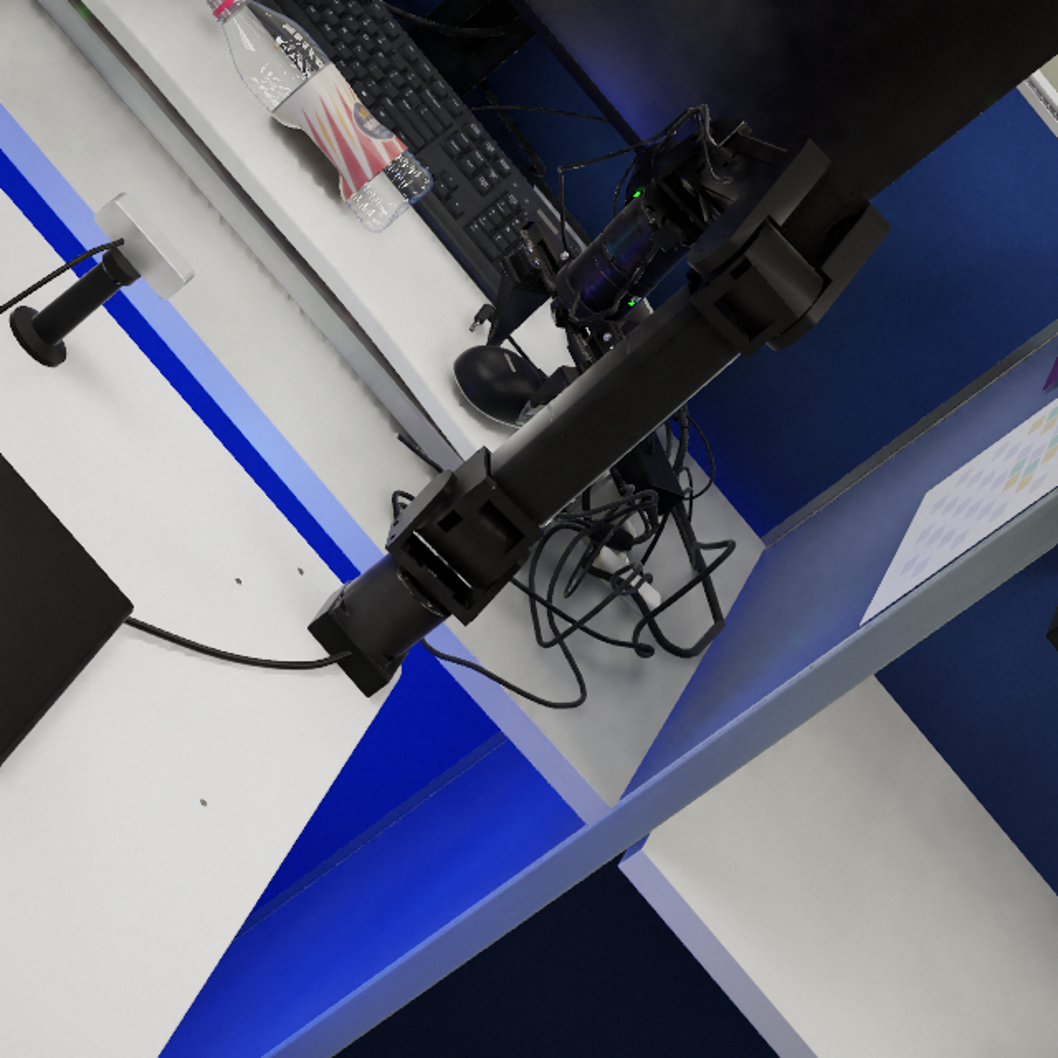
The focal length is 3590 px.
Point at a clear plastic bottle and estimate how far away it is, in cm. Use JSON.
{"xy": [286, 57], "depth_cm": 273.9}
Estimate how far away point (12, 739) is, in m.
2.048
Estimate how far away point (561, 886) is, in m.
2.679
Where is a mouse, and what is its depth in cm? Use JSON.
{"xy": [491, 382], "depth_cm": 272.0}
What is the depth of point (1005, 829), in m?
3.223
